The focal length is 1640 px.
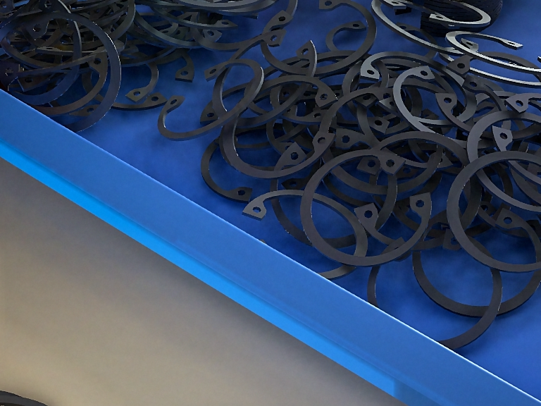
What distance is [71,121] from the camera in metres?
0.499

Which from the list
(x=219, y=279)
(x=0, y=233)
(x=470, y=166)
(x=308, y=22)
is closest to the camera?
(x=219, y=279)

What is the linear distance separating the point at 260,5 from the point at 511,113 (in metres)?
0.093

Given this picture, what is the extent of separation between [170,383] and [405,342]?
0.071 metres

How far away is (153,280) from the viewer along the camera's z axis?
0.451 meters

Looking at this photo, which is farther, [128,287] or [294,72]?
[294,72]

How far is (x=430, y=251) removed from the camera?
45.0 cm

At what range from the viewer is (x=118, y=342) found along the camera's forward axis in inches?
17.09

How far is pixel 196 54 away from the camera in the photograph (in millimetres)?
521

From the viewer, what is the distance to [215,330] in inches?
17.16

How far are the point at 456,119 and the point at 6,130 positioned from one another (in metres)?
0.125

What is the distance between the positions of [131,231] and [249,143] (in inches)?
2.93

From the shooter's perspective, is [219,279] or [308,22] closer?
[219,279]

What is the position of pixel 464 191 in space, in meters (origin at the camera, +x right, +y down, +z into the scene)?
(0.053, -0.003, 0.453)

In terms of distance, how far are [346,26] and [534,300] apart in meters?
0.129

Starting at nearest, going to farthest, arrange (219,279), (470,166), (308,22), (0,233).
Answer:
1. (219,279)
2. (470,166)
3. (0,233)
4. (308,22)

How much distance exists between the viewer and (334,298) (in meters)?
0.394

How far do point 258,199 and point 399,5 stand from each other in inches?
3.29

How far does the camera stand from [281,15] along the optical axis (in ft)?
1.649

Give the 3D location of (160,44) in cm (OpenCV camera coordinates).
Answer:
(-3.4, -5.0, 51.5)

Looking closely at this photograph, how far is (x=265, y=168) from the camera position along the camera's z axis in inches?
18.44

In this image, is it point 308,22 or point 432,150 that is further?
point 308,22

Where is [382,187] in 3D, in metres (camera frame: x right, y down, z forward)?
(0.031, -0.004, 0.453)
